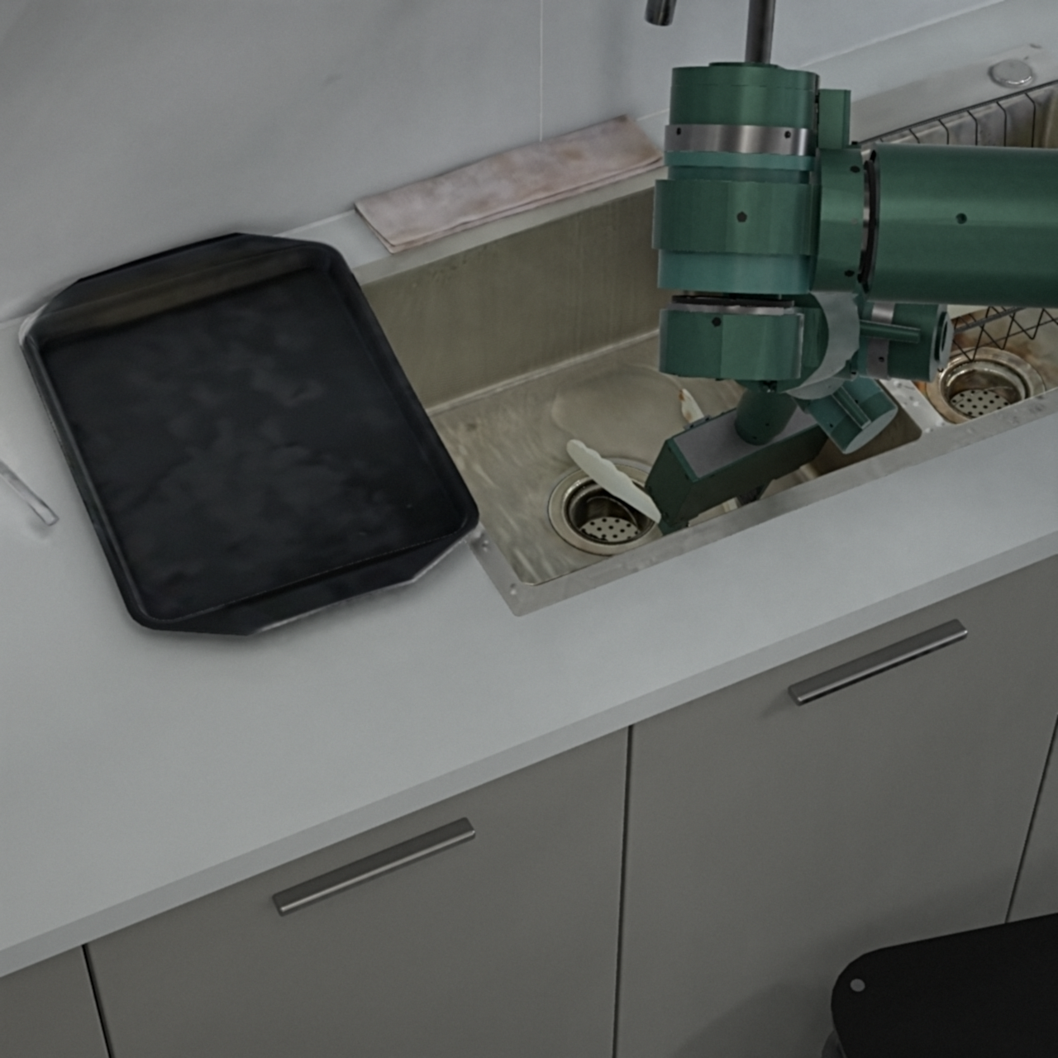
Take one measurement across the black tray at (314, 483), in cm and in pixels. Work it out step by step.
Real size ≈ 28.6 cm
Edge pixels: (81, 497), (401, 366)
Size in the image = sqrt((401 - 81)^2 + (497 - 366)^2) = 346 px
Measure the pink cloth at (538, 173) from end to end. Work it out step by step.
Real size ≈ 27.9 cm
Edge pixels: (369, 229), (649, 138)
Size in the image = sqrt((649 - 369)^2 + (229 - 138)^2) = 294 px
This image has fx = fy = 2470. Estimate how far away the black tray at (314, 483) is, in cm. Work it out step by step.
Depth = focal length * real size / size in the image = 2470 * 28.6 / 346 = 204.2 cm
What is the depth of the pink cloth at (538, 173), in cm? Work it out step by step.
Depth = focal length * real size / size in the image = 2470 * 27.9 / 294 = 234.4 cm
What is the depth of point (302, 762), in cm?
178.4
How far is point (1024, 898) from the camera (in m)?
2.418
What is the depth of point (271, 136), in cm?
209.3
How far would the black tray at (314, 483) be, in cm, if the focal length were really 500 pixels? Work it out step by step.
Depth = focal length * real size / size in the image = 500 * 28.6 / 346 = 41.3 cm
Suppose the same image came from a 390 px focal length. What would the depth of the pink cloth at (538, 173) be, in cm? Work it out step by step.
Depth = focal length * real size / size in the image = 390 * 27.9 / 294 = 37.0 cm
